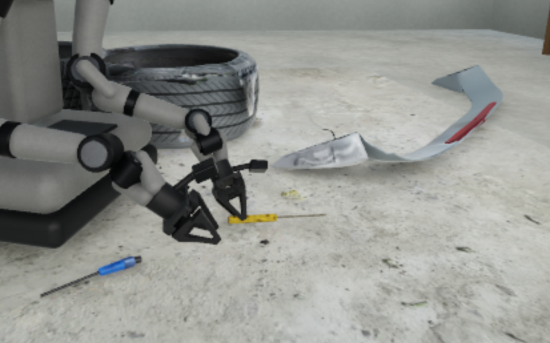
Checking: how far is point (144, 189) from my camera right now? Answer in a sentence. The depth of point (144, 189) is 3.1 feet.
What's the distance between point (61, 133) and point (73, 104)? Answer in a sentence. Measured in 3D, the distance from point (61, 133) to point (73, 104) is 3.7 feet.
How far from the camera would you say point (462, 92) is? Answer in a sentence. In this image, the depth of point (462, 92) is roughly 8.6 feet.
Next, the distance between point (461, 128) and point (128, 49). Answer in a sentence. The 3D distance between point (461, 128) and point (128, 49) comes to 4.2 feet.
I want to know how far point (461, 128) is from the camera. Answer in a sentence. The z-distance from the camera to point (461, 128) is 6.3 feet.
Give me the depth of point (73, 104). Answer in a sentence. Point (73, 104) appears at a camera distance of 6.4 feet.
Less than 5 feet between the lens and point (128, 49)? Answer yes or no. No.
